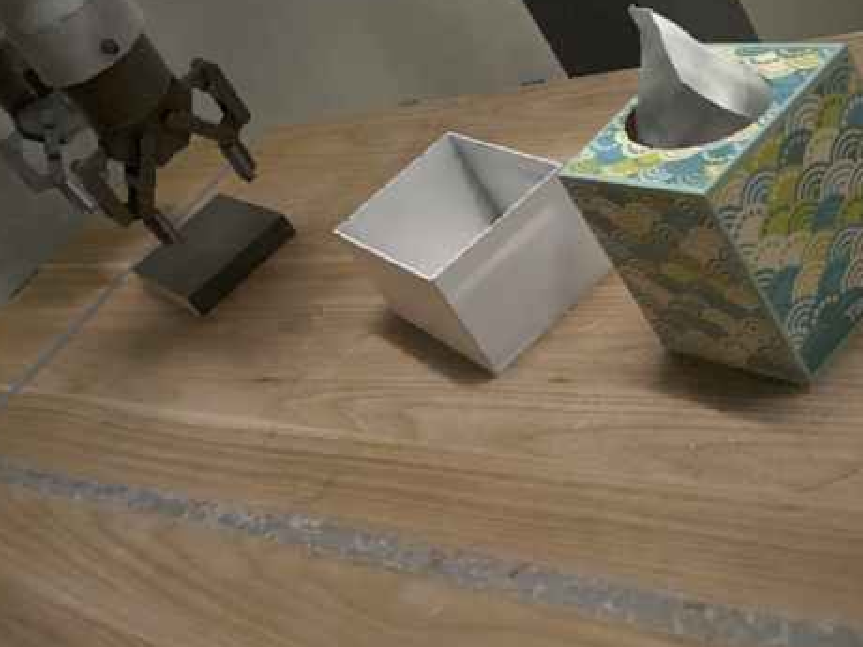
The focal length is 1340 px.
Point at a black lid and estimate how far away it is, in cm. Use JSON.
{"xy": [257, 231], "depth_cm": 116.7}
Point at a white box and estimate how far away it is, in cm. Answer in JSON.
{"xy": [518, 250], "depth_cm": 81.3}
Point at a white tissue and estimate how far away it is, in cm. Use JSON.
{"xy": [674, 105], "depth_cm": 70.0}
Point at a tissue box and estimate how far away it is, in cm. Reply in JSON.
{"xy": [803, 207], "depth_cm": 63.6}
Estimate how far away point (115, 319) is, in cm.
126.3
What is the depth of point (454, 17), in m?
1.914
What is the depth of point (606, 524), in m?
0.672
